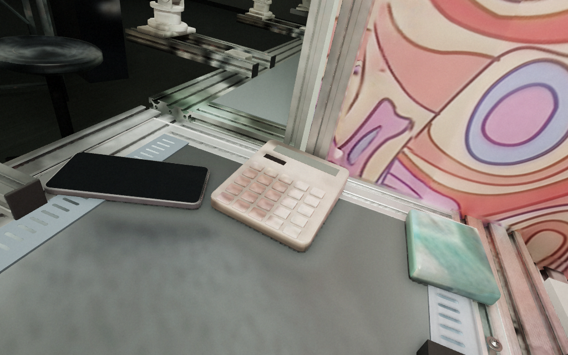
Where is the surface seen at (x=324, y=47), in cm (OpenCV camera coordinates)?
(5.2, -16.9, 39.5)

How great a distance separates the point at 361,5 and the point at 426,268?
26.9cm

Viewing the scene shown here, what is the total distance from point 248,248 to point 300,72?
25.7 cm

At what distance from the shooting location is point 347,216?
369 mm

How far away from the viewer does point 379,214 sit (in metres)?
0.38

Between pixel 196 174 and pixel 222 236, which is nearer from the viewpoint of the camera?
pixel 222 236

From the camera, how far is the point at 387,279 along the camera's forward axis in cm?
30.0

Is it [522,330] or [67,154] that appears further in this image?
[67,154]

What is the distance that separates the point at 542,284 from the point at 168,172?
1.428 ft

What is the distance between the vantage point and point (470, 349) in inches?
9.92

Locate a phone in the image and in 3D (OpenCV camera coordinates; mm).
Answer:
(106, 184), at (-190, 7, 327)

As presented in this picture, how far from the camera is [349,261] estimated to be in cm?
31.0

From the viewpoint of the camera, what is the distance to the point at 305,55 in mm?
413

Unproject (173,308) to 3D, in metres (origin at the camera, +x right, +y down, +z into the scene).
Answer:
(-0.087, 0.103, 0.239)

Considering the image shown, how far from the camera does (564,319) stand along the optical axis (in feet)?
0.97

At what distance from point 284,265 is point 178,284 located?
0.10 metres

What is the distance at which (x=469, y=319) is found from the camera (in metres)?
0.28

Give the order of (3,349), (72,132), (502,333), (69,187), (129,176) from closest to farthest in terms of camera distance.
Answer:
1. (3,349)
2. (502,333)
3. (69,187)
4. (129,176)
5. (72,132)

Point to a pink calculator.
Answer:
(295, 183)
